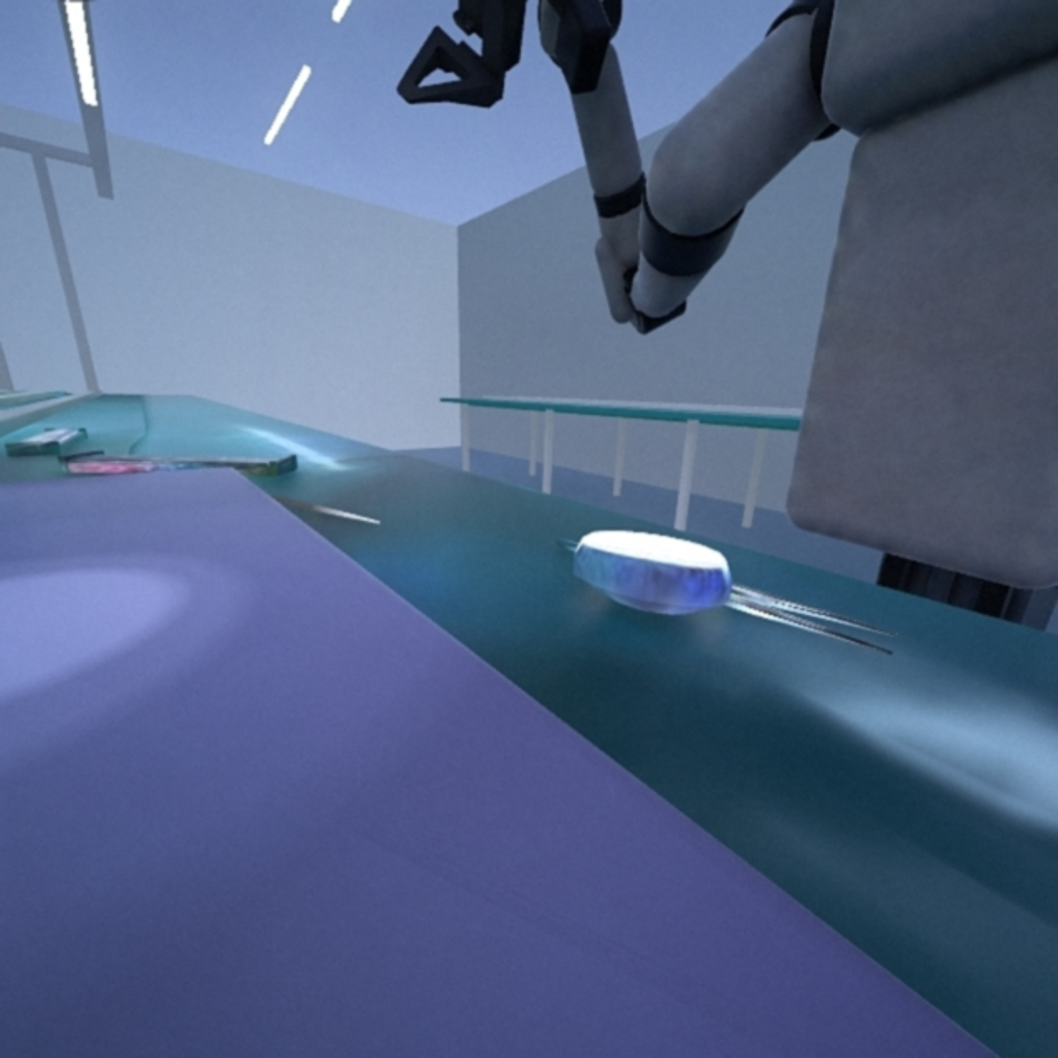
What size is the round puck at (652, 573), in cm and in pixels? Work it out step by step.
True size ≈ 5.8 cm
Edges: (573, 560), (732, 586)
Size in pixels = √((732 − 573)² + (586 − 560)²) = 161 px
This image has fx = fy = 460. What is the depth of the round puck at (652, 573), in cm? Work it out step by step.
Distance = focal length × true size ÷ size in pixels = 460 × 5.8 ÷ 161 = 16.6 cm
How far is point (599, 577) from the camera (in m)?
0.175
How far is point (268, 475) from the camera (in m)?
0.407
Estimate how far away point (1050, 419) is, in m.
0.248
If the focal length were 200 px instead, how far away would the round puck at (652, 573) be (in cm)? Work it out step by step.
Distance = focal length × true size ÷ size in pixels = 200 × 5.8 ÷ 161 = 7.2 cm
